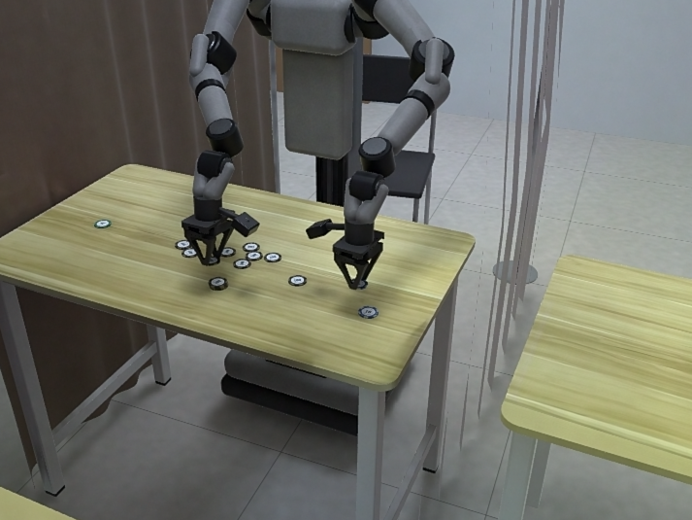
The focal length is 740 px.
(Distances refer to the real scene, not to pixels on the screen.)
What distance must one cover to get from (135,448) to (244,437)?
1.035ft

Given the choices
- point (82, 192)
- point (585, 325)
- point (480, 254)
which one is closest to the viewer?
point (585, 325)

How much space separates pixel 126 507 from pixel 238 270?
816 mm

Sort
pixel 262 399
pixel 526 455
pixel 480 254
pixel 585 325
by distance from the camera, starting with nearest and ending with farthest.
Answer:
pixel 526 455, pixel 585 325, pixel 262 399, pixel 480 254

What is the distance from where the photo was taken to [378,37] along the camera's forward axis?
175.5 centimetres

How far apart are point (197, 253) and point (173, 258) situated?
0.552 ft

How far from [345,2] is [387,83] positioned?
111.5 centimetres

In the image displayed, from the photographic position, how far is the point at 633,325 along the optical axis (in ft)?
4.777

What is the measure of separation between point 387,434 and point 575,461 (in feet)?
1.775

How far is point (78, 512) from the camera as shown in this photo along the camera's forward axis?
6.453 feet

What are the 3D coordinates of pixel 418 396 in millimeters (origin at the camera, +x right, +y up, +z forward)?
(232, -433, 2381)

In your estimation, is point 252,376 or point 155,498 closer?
point 155,498

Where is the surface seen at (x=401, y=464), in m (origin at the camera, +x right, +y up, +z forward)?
(0.158, -0.581, 2.131)

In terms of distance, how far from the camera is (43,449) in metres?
1.918

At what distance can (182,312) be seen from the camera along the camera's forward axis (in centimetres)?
147.5

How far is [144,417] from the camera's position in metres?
2.280

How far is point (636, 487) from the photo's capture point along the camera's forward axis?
6.787 feet

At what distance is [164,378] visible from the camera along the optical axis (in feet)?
7.839

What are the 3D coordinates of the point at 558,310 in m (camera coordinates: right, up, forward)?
(0.425, -0.101, 1.496)

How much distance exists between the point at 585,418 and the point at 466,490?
2.967 feet

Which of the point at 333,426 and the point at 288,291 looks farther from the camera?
the point at 333,426

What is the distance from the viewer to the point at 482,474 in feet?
6.891

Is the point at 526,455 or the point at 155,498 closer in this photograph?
the point at 526,455
